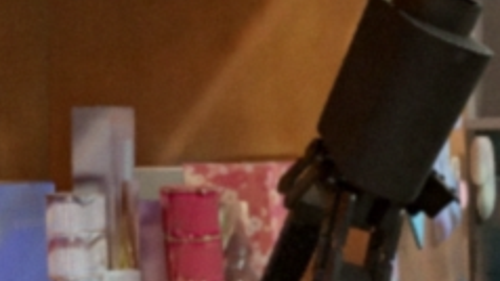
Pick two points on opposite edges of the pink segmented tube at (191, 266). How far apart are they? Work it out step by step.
Actual size ≈ 4.2 cm
Edge pixels: (166, 268), (222, 265)
Size in pixels = sqrt((222 - 166)^2 + (268 - 265)^2) = 56 px
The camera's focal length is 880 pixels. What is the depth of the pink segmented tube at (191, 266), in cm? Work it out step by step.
Depth = focal length * actual size / size in pixels = 880 * 4.2 / 56 = 66.0 cm
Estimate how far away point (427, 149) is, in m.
0.408
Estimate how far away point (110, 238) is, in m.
0.640
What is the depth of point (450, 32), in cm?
40.8
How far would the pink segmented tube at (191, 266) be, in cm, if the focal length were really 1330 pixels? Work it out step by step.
Depth = focal length * actual size / size in pixels = 1330 * 4.2 / 56 = 99.8 cm
